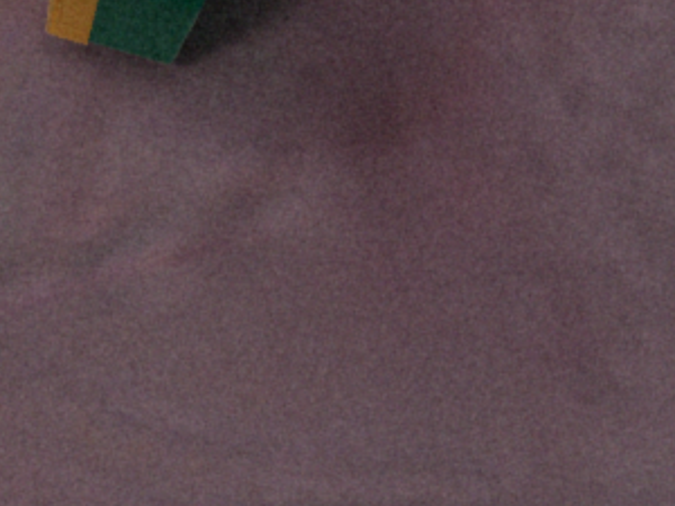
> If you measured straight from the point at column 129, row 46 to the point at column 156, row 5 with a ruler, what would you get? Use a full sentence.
The point at column 129, row 46 and the point at column 156, row 5 are 40mm apart.
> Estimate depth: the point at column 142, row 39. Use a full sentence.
From the lens, the point at column 142, row 39 is about 313mm away.
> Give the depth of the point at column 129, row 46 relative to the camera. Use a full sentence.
From the viewpoint of this photo, the point at column 129, row 46 is 322mm away.
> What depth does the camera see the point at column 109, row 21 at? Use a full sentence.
Looking through the camera, the point at column 109, row 21 is about 307mm away.
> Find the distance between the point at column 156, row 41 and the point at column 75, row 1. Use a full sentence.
The point at column 156, row 41 and the point at column 75, row 1 sit about 27mm from each other.
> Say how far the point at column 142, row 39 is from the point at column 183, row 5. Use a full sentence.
Going straight from the point at column 142, row 39 to the point at column 183, row 5 covers 37mm.
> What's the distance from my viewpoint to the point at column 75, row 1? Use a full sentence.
The point at column 75, row 1 appears at a camera distance of 297mm.
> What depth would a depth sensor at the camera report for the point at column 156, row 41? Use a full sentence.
The camera sees the point at column 156, row 41 at a depth of 311mm.
